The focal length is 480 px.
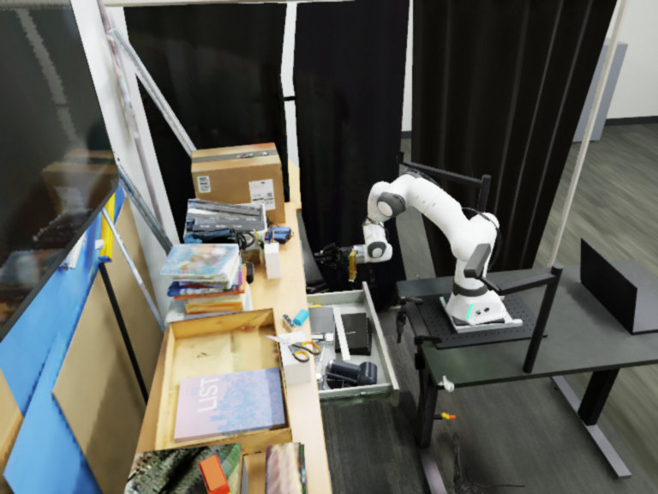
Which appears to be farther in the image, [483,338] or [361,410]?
[361,410]

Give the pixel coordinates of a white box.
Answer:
(298, 371)

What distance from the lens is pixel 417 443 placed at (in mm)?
2297

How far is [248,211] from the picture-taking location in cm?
207.3

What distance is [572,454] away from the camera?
2296 mm

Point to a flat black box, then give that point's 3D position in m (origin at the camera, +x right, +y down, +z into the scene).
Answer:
(356, 342), at (0.103, 0.353, 1.767)

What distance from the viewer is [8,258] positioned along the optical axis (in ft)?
3.42

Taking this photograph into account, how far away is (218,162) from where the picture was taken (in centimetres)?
213.8

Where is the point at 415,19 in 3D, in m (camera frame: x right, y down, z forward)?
(0.418, -1.105, 2.324)

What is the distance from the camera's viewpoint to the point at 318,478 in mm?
1208

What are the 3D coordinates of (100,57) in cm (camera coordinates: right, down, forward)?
(-104.9, -86.8, 219.7)

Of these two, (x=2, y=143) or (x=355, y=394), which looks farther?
(x=355, y=394)

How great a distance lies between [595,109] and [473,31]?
2.785 feet

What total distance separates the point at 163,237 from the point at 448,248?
6.076 feet

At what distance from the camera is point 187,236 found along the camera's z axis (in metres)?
1.77

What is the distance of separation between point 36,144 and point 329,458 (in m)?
1.85

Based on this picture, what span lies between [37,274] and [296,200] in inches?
81.83

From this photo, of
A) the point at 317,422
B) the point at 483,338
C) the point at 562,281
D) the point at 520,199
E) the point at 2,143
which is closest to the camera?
the point at 2,143

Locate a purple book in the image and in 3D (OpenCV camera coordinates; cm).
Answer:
(241, 400), at (-25.6, 44.8, 139.2)

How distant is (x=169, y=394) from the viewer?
1435mm
